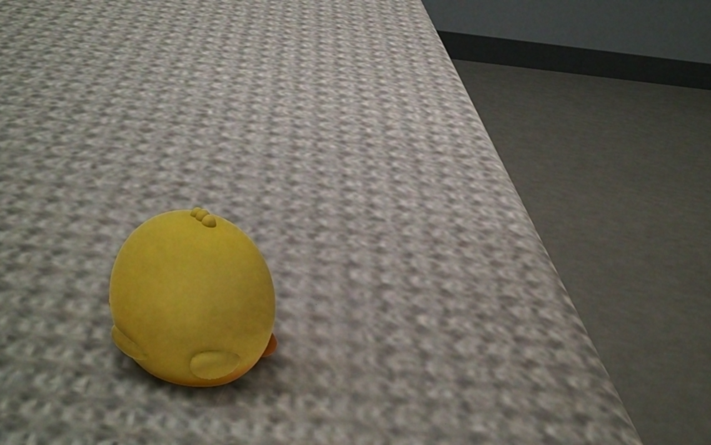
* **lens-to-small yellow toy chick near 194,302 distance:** 9.6 inches.
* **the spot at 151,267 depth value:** 9.7 inches.
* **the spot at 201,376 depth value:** 9.8 inches.
